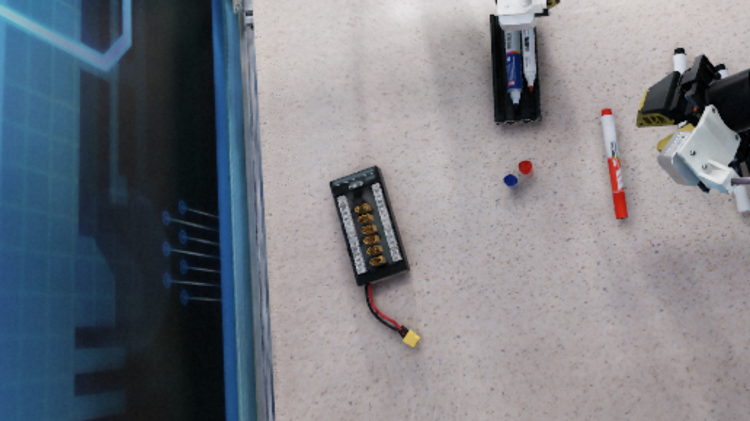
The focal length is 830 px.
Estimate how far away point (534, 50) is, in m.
1.067
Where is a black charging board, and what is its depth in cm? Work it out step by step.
Pixel: (369, 196)
Endpoints: (350, 261), (403, 246)
Apparent span = sqrt((403 - 350)**2 + (261 - 246)**2) = 55 px
True span ~ 7.2 cm
Depth = focal length * true span / apparent span = 830 * 7.2 / 55 = 108.7 cm
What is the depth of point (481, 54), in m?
1.108
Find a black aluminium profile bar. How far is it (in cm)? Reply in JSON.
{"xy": [500, 96], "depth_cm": 107.5}
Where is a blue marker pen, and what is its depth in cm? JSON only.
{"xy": [513, 74], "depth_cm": 105.5}
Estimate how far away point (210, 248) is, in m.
1.079
